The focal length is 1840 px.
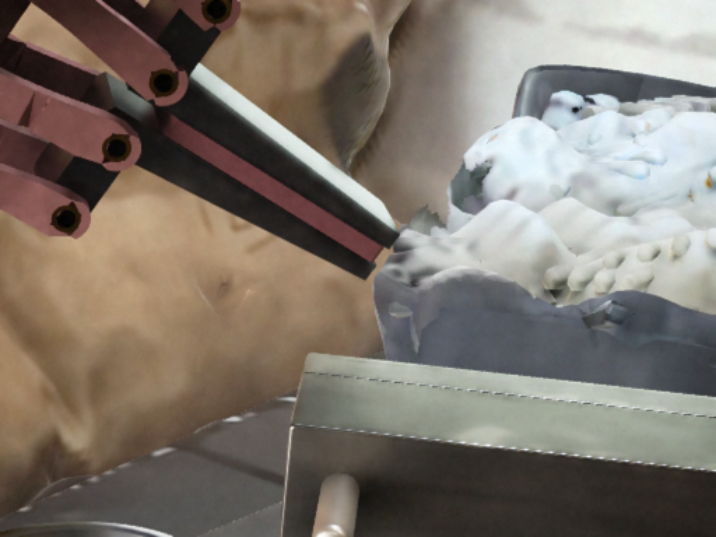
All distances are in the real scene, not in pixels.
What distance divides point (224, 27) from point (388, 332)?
321mm

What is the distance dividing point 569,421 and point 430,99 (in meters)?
0.724

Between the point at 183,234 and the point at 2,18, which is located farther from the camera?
the point at 183,234

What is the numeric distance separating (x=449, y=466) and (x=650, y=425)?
1.88 inches

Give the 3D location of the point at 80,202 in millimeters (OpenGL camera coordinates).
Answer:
(-57, 14, -377)

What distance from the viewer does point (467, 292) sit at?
25.17 inches

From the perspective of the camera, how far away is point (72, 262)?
33.57 inches

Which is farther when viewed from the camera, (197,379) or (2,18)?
(197,379)

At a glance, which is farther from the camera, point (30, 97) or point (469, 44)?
point (469, 44)

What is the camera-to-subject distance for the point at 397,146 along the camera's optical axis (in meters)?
1.123

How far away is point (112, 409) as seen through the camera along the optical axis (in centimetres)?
87.3

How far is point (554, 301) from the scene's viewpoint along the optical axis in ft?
2.180

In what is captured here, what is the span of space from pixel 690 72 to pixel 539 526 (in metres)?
0.656

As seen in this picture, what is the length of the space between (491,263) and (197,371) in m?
0.276

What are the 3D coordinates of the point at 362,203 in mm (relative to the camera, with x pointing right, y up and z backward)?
(1, 14, -400)

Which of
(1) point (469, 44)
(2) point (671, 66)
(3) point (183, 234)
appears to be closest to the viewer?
(3) point (183, 234)

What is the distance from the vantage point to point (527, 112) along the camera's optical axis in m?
0.866

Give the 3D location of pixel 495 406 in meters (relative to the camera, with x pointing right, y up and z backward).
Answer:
(0.029, -0.029, -0.394)

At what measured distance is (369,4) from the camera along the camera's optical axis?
1018 millimetres

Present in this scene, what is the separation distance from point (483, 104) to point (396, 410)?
0.713 meters

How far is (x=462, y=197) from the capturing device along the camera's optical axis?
2.627 ft

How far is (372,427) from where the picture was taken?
1.231 ft

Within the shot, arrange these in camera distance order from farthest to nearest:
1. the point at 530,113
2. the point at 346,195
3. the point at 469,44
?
the point at 469,44 → the point at 530,113 → the point at 346,195
